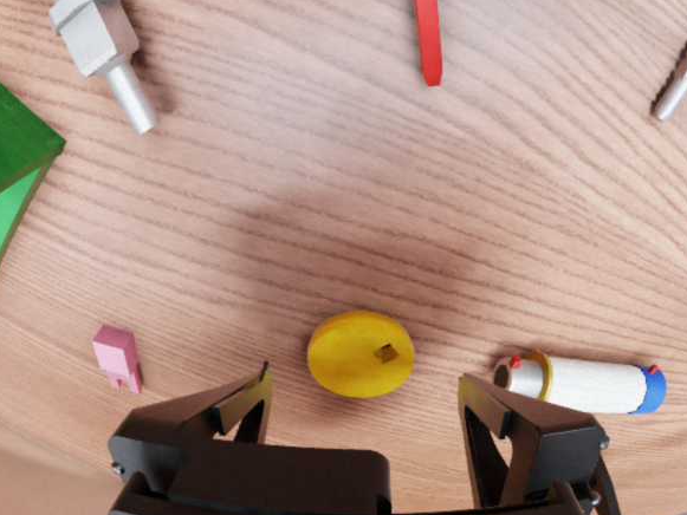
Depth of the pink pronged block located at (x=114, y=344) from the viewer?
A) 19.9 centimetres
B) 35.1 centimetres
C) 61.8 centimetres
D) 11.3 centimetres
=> A) 19.9 centimetres
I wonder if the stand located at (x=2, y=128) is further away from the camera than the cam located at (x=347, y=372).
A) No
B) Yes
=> A) No
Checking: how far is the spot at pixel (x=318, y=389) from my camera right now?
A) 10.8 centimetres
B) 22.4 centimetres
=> B) 22.4 centimetres
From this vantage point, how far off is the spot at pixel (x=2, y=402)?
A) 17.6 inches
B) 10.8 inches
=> B) 10.8 inches
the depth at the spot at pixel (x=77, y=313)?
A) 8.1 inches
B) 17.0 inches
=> A) 8.1 inches
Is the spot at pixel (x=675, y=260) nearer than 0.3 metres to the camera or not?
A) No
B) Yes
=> B) Yes
